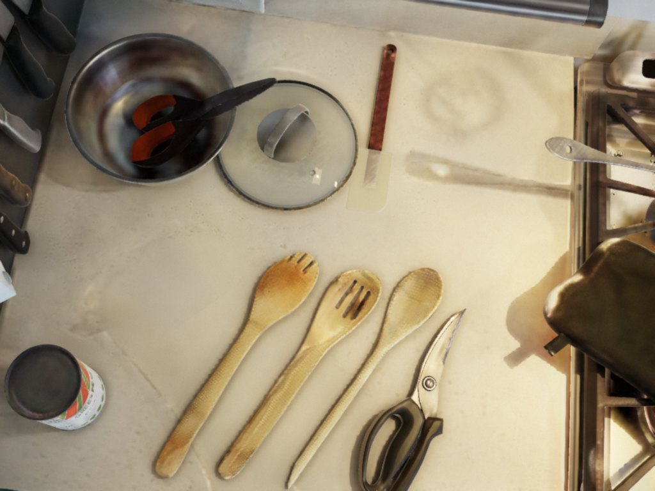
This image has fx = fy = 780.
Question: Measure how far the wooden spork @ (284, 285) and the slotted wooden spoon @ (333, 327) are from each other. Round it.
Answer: ~8 cm

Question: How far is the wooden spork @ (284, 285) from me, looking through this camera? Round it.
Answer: ~92 cm

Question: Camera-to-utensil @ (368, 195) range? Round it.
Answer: ~96 cm

